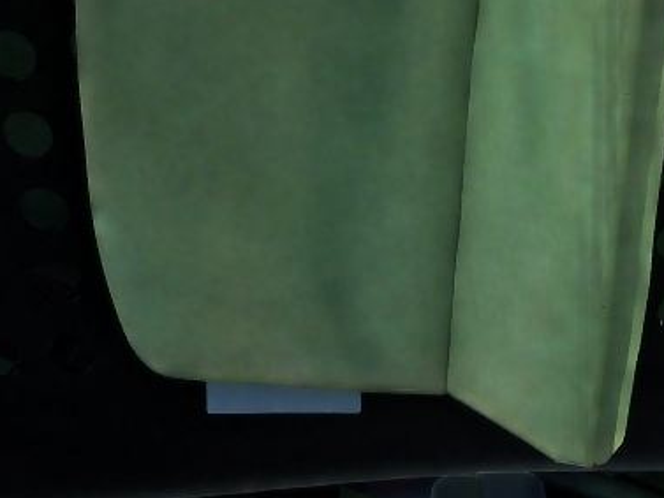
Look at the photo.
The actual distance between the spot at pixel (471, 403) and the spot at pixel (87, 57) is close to 0.136 metres.
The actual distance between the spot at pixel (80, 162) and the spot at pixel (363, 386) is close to 0.099 metres.
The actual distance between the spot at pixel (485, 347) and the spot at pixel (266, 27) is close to 0.101 metres.
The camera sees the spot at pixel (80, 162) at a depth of 0.374 metres.
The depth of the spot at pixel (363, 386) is 0.375 metres.
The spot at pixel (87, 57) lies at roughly 0.342 metres from the camera.
